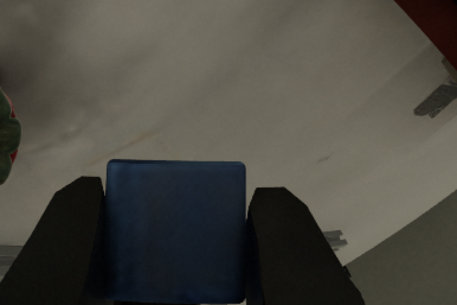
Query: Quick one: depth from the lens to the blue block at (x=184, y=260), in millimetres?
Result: 87 mm
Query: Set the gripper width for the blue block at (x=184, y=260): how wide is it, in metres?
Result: 0.029 m
